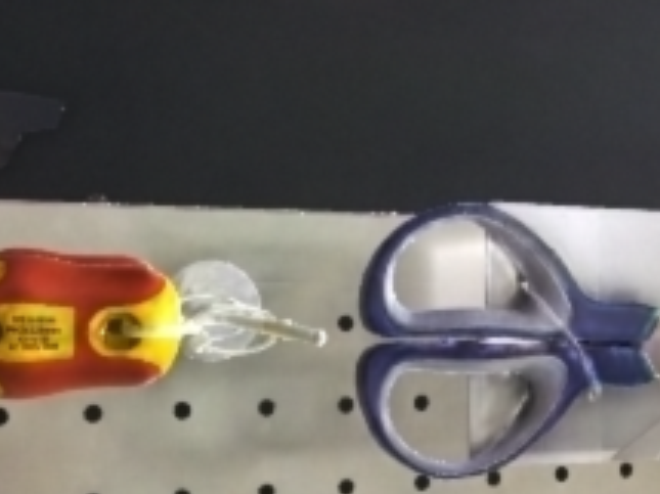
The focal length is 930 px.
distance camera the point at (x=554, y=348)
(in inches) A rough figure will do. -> 10 in.
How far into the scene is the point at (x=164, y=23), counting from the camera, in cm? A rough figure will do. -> 37 cm or so.
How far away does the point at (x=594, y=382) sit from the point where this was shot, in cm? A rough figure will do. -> I'd say 25 cm.
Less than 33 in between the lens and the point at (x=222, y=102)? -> Yes
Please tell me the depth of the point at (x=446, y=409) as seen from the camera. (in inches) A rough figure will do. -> Its depth is about 13 in.
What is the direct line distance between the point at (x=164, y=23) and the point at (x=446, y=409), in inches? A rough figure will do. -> Close to 7 in.
